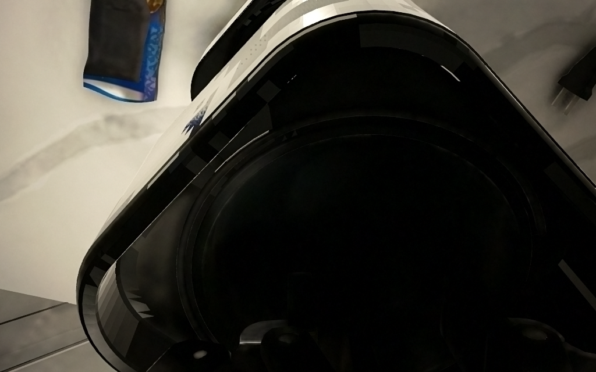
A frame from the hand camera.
> Which way is the black power cord seen at [575, 79], left or right of the gripper jaws?
right
> What's the left-right and up-down distance between where the gripper is pointing and the black container seen at [429, 214], in inches? Count right and down as positive.
[1.2, -0.4]
> How far forward until the jaws are level with the black container seen at [429, 214], in inches?
2.1
> Determine, in the wrist camera frame, whether the TCP must shift up or down to point straight at the blue wrapped snack bar seen at [114, 76].
up
> For the next grasp on the blue wrapped snack bar seen at [114, 76], shift left or shift right?
left
> vertical gripper-frame offset to the black power cord seen at [575, 79], in inches? Use signs: + is down.
-2.2
